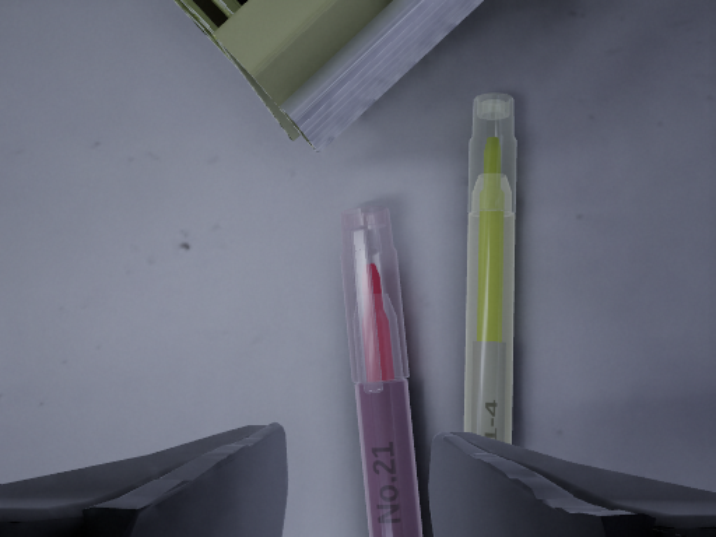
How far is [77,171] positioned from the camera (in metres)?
0.198

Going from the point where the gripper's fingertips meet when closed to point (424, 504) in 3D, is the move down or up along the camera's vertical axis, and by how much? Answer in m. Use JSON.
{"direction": "down", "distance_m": 0.035}

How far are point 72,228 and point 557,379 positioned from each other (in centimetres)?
12.1

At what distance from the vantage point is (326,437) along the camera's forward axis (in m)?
0.186

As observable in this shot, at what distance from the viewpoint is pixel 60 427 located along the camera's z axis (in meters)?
0.193

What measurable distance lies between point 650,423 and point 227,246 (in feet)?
0.346

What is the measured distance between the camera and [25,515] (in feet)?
0.115

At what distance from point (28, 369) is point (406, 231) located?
0.319 feet

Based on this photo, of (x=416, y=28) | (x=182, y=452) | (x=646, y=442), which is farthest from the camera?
(x=646, y=442)

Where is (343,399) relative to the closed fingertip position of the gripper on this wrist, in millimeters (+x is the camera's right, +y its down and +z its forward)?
(-3, 12, 84)

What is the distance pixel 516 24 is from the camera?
19.0 centimetres

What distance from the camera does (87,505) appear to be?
0.043 metres

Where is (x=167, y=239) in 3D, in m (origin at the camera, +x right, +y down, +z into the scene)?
(-0.046, -0.007, 0.194)

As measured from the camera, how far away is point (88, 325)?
194 mm

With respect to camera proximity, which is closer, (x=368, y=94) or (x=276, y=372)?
(x=368, y=94)

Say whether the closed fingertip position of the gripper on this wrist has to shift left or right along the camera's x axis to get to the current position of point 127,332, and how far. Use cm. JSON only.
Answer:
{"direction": "left", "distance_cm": 5.5}

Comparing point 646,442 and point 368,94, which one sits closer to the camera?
point 368,94

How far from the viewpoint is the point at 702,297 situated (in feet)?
0.593

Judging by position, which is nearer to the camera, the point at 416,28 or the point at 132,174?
the point at 416,28

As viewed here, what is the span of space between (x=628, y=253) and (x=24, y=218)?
0.145 m

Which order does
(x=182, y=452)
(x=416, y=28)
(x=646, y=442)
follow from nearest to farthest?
(x=182, y=452) < (x=416, y=28) < (x=646, y=442)

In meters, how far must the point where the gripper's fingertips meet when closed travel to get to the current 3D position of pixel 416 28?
0.056

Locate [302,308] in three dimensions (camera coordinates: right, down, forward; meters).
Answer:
(-0.013, 0.009, 0.190)

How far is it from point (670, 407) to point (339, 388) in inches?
2.94

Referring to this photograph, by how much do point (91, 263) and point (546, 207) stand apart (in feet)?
0.360

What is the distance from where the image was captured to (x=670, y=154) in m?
0.184

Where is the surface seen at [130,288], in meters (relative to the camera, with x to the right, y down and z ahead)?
(-0.055, 0.005, 0.194)
